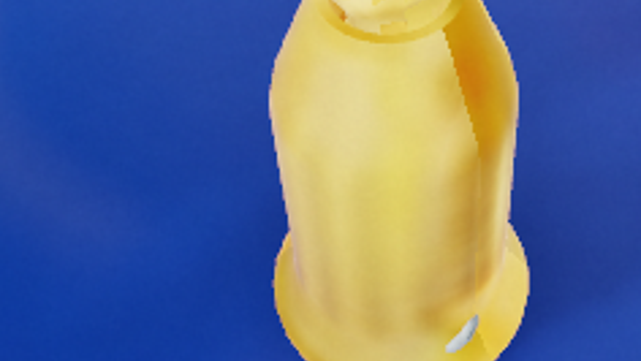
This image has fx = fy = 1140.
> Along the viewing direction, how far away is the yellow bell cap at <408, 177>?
approximately 0.113m
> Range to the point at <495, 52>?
approximately 0.113m
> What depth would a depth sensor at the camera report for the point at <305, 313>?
approximately 0.145m
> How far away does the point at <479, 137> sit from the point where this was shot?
approximately 0.113m
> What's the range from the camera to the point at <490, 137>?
approximately 0.114m
